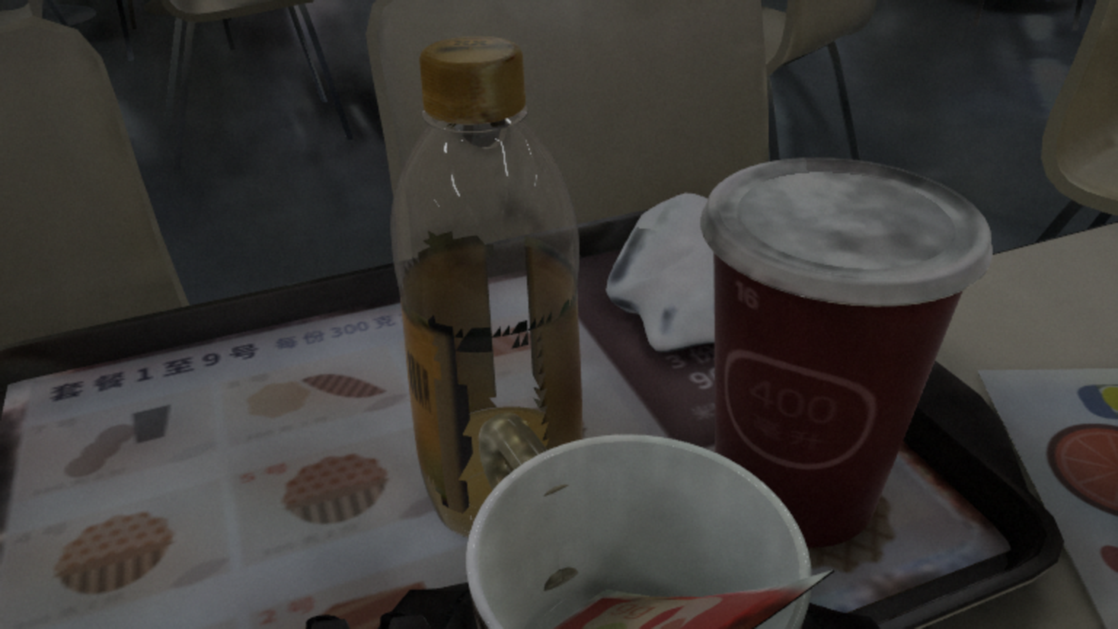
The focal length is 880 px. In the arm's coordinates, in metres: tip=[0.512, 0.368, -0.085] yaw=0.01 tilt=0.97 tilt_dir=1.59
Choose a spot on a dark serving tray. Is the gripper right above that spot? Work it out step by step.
Dark serving tray: at (971, 449)
Spot straight below the gripper: (632, 609)
Offset right in the image ≈ 0.132 m
Offset up in the image ≈ 0.121 m
Image right, in the arm's axes = (cos(yaw), sin(yaw)) = (cos(0.01), sin(0.01)) = (1.000, 0.010)
Image up, in the arm's axes = (-sin(yaw), cos(yaw)) = (-0.010, 1.000)
Move = offset right · image right + offset up · image up = 0.132 · (1.000, 0.010) + 0.121 · (-0.010, 1.000) = (0.131, 0.122) m
Target = tip + move = (0.512, 0.368) + (0.131, 0.122) = (0.643, 0.490) m
Distance to move = √(0.131² + 0.122²) = 0.179 m
Lined up (within 0.02 m)? 0.179 ≥ 0.02, so no
